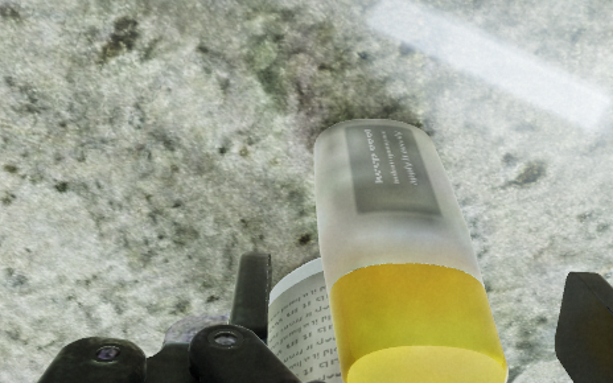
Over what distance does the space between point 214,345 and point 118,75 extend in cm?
14.7

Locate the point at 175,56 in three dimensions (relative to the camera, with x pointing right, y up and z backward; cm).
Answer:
(-4.4, 4.5, -23.4)

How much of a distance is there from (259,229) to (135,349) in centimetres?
15.8

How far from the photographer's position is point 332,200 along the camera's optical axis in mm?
202

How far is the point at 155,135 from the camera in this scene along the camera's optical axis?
24.9 centimetres

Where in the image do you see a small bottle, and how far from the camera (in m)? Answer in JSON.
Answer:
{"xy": [395, 211], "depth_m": 0.190}

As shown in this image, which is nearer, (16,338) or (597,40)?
(597,40)

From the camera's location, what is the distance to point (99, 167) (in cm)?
25.5

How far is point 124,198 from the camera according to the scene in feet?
0.861

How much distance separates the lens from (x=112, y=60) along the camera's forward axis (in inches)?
9.24

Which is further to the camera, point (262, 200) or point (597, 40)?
point (262, 200)

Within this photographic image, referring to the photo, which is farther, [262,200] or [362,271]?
[262,200]

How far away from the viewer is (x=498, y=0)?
226 millimetres

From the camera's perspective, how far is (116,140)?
25.0cm

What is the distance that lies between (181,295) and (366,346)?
152 millimetres

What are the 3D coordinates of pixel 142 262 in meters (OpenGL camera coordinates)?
(-0.065, -0.028, -0.278)

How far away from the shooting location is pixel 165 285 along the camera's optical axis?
0.284 m

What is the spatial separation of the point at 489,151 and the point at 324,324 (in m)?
0.084
